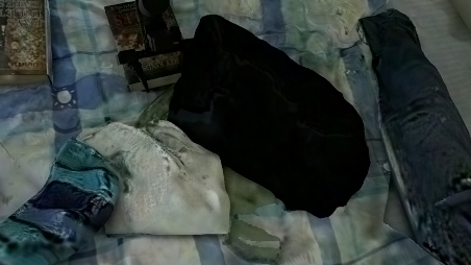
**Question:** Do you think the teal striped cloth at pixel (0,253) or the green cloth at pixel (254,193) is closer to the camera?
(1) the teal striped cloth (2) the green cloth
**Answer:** 1

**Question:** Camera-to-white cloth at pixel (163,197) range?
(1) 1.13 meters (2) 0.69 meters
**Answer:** 1

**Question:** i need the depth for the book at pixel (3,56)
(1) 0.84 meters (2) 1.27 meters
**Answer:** 2

